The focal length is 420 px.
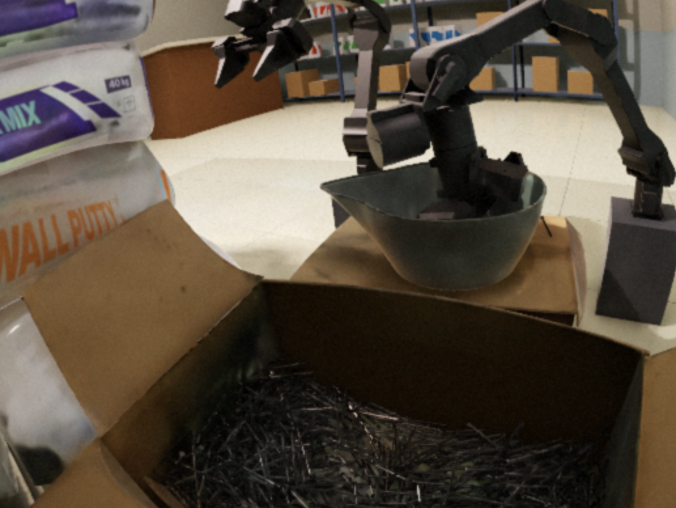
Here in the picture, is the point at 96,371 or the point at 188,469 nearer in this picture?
the point at 96,371

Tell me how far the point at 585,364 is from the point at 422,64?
357 mm

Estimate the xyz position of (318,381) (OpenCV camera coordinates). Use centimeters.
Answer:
(-2.6, 16.6, 52.9)

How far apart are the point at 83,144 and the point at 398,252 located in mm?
365

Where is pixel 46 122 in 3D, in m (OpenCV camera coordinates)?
(-0.270, -0.118, 0.309)

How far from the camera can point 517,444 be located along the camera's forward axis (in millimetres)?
382

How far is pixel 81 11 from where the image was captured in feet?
0.97

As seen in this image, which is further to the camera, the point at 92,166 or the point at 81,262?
the point at 92,166

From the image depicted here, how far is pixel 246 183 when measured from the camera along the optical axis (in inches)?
72.67

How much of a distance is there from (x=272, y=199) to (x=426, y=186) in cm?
103.0

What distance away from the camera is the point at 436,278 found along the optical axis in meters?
0.48

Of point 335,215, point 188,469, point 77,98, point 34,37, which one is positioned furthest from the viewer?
point 335,215

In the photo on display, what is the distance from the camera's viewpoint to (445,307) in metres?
0.41

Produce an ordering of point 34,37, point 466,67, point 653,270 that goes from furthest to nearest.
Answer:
point 653,270 > point 466,67 > point 34,37

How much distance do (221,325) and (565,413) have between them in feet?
1.23

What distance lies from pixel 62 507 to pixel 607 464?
483 millimetres

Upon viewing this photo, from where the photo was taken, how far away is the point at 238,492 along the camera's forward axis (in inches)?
14.66

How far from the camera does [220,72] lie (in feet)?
2.00

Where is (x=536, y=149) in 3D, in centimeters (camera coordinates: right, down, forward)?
(96.1, -49.6, 183.1)

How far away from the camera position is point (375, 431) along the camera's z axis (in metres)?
0.46

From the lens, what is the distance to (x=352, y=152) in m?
0.94

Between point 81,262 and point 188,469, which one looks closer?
point 81,262

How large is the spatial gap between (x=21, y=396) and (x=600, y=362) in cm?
53.4
